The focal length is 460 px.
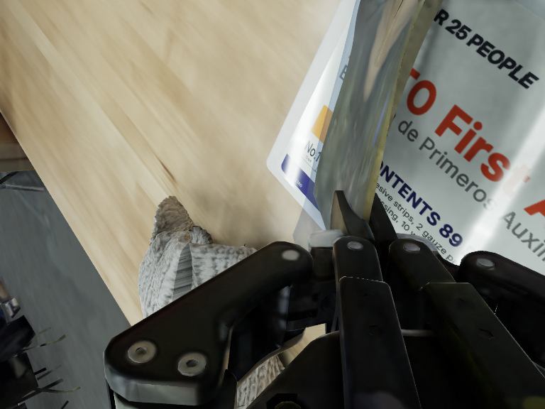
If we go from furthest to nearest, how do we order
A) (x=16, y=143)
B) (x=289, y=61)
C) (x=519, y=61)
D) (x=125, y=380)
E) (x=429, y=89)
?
1. (x=16, y=143)
2. (x=289, y=61)
3. (x=429, y=89)
4. (x=519, y=61)
5. (x=125, y=380)

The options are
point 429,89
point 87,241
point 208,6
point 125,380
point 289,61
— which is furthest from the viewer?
point 87,241

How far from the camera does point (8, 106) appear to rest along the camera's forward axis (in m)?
0.695

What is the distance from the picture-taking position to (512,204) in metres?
0.168

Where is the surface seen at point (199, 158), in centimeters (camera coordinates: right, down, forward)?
(-5.6, -3.5, 35.8)

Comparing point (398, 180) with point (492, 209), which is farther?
point (398, 180)

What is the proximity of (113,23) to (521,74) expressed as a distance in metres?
0.347

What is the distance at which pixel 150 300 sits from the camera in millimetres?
314

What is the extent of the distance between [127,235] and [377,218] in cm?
39.7

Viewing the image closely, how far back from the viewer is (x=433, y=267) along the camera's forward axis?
119 millimetres

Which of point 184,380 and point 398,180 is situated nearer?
point 184,380

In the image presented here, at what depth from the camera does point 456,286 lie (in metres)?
0.104

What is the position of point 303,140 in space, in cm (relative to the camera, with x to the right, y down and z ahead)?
(1.6, -3.2, 23.5)

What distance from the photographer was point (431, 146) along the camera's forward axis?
185 millimetres

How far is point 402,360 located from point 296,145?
16.6cm

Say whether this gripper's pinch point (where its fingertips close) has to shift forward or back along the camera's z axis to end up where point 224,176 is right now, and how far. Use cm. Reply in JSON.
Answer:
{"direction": "forward", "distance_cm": 16.7}

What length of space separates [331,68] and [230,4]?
112mm

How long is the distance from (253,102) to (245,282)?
205mm

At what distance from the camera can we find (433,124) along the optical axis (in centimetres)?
18.2

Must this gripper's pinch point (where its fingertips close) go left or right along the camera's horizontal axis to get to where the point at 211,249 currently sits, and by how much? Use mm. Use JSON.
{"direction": "left", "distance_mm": 66}

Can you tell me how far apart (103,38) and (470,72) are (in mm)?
352

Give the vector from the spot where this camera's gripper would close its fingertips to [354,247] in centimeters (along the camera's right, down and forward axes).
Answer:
(-0.7, 0.8, -4.8)

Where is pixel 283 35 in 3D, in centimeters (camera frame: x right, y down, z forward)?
(0.6, -9.5, 26.3)

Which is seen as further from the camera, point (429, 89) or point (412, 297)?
point (429, 89)

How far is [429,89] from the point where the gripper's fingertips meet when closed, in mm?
57

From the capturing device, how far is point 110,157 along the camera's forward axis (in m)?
0.477

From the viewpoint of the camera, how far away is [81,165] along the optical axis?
54.1cm
